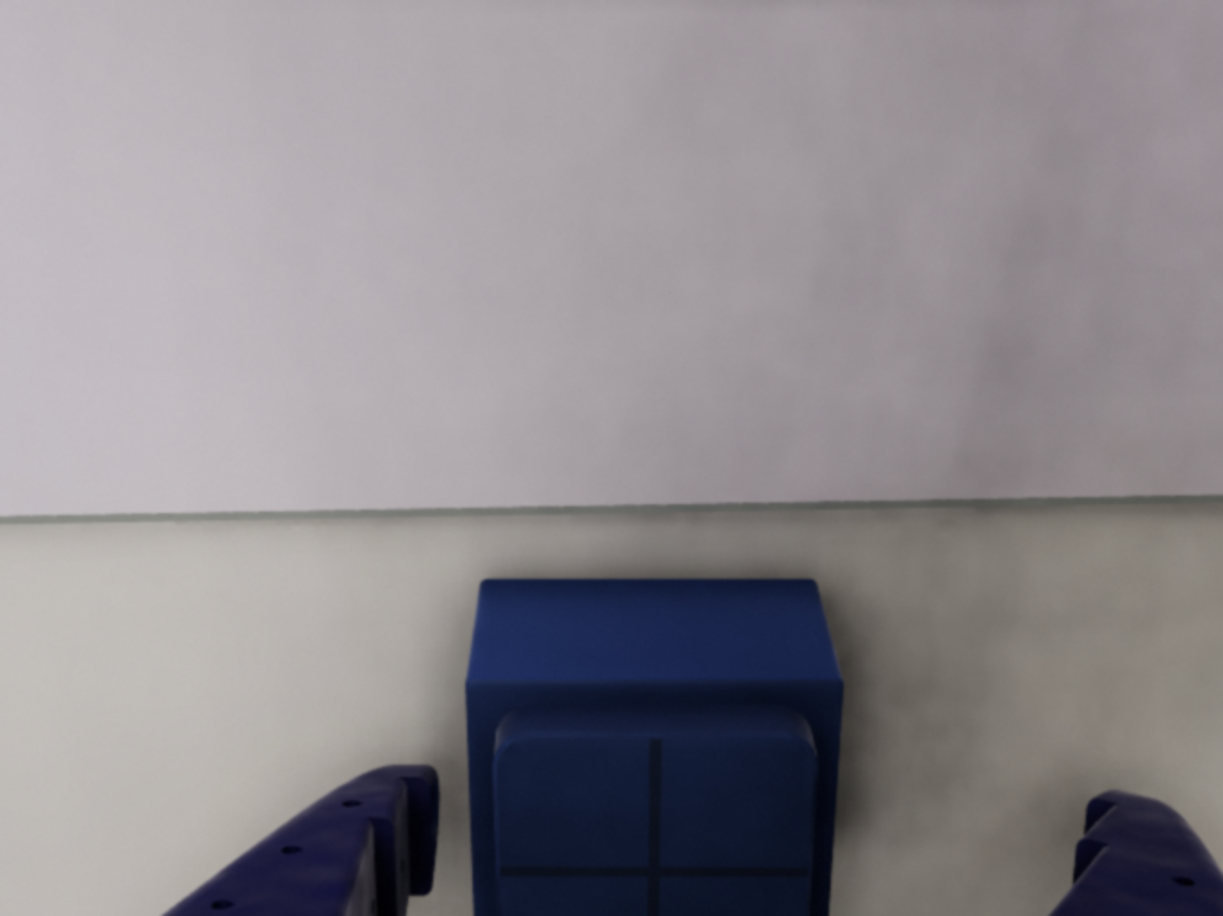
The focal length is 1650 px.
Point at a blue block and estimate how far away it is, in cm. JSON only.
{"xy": [665, 833], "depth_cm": 13.6}
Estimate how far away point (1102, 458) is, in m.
0.15
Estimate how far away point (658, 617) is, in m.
0.15
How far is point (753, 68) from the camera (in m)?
0.13
